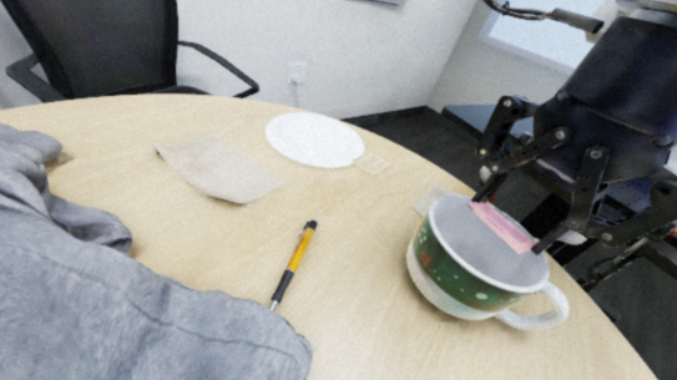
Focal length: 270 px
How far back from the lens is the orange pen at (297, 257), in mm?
293 millimetres

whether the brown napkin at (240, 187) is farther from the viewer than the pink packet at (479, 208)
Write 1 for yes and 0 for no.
1

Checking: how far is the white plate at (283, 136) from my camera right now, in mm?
465 millimetres

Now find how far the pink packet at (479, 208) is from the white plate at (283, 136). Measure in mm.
320 millimetres

